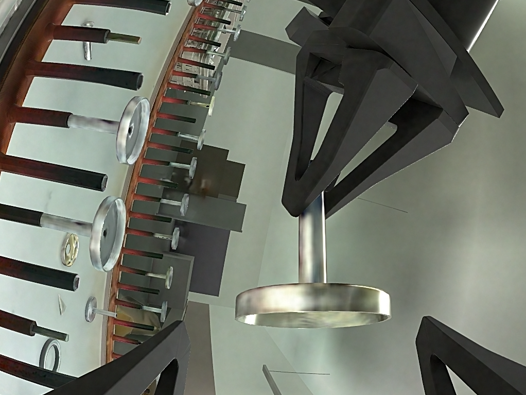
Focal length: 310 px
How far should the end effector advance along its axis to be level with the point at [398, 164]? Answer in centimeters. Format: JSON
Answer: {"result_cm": 4.6}
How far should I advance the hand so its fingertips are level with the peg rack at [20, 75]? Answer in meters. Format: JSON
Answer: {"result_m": 0.170}
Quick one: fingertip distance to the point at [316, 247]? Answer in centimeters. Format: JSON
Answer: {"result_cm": 3.9}
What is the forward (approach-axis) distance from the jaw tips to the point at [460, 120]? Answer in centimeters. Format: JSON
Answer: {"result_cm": 4.5}
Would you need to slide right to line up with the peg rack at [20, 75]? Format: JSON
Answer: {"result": false}
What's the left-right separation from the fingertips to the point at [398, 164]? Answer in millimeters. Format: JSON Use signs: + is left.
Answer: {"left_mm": -43}
